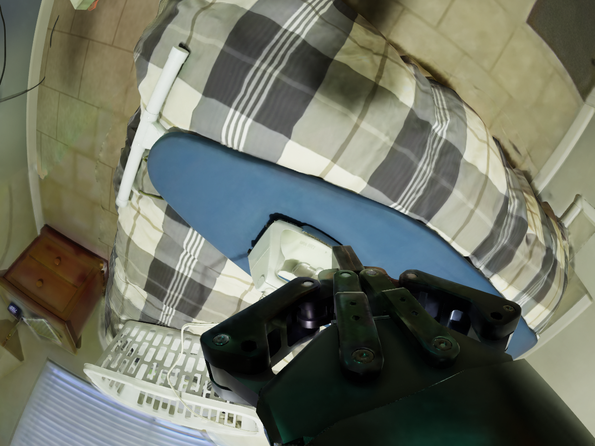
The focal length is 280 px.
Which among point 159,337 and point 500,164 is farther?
point 159,337

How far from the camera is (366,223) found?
462 millimetres

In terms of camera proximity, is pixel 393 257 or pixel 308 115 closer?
pixel 308 115

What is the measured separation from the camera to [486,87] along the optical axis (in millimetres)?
903

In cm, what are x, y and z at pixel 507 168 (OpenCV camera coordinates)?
(56.2, -14.5, 59.1)

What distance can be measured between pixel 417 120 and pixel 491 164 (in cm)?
21.7

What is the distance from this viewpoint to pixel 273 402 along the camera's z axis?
2.41 inches

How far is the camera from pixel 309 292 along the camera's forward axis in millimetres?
112

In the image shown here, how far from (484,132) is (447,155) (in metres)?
0.174

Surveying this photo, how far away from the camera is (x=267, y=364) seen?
0.080 m

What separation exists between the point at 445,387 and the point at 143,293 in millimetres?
823

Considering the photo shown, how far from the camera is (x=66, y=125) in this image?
1.079 metres

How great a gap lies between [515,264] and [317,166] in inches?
21.57

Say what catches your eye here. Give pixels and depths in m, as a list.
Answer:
- nightstand drawer (46,289): 1.209 m
- white laundry basket (166,345): 0.736 m
- iron power cord (192,324): 0.418 m

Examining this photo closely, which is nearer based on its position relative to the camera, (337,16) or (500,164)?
(337,16)

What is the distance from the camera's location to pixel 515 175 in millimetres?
578

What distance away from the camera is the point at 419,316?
8.5 cm

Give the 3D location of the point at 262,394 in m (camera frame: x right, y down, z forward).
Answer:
(-0.009, 0.047, 0.066)
